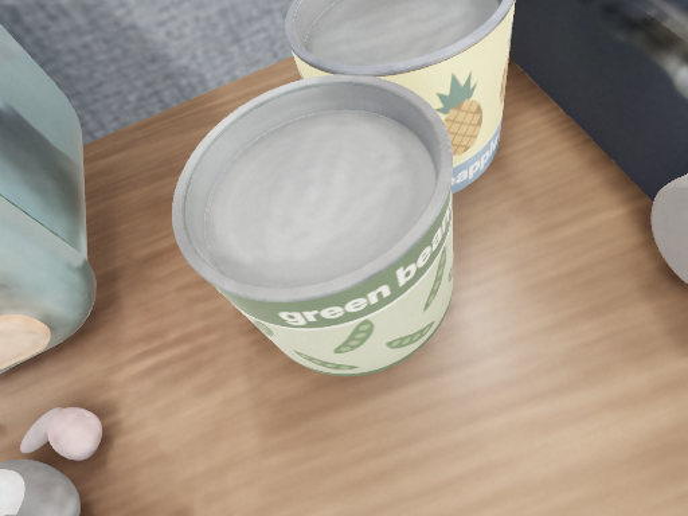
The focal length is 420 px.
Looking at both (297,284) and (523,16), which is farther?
(523,16)

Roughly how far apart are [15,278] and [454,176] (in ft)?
0.43

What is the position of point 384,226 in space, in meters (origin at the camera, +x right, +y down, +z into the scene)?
(0.009, -0.007, 0.091)

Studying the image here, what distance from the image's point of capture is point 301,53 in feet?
0.37

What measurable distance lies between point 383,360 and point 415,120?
0.06 metres

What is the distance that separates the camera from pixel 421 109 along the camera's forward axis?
9.4cm

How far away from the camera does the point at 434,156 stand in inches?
3.70

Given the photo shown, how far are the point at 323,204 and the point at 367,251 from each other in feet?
0.06

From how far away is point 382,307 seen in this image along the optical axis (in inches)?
3.45

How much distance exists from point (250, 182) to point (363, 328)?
47 mm

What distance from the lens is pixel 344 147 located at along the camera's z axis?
0.11 m

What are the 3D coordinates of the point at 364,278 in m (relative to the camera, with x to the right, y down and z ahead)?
(0.004, 0.004, 0.076)

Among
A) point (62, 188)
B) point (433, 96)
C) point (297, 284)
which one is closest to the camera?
point (297, 284)

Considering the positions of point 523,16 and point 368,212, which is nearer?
point 368,212

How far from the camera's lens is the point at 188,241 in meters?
0.09

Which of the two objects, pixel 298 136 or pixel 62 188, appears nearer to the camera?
pixel 298 136

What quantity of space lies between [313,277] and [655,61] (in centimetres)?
9.9

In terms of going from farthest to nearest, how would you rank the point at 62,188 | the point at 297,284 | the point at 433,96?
the point at 62,188, the point at 433,96, the point at 297,284

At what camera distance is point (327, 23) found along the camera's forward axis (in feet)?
0.44

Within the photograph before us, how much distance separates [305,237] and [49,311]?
0.09m

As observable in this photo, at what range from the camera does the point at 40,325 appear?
0.13 meters

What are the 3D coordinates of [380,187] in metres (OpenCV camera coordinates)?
(0.008, -0.016, 0.097)

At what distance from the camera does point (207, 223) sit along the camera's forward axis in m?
0.10
